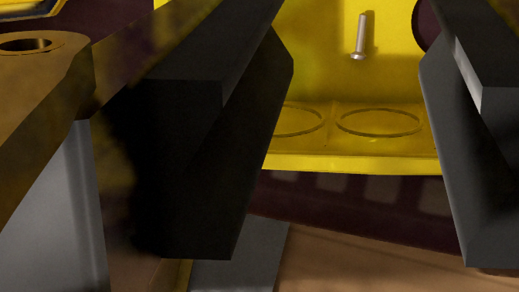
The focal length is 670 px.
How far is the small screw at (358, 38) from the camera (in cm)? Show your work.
Physical span ≈ 1.3 cm
Endpoints: (358, 60), (359, 14)
Span in the image = sqrt((359 - 358)^2 + (60 - 14)^2) = 46 px
Depth = focal length * physical span / span in the image = 670 * 1.3 / 46 = 18.9 cm
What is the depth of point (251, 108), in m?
0.096
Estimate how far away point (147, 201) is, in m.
0.066
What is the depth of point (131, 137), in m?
0.061
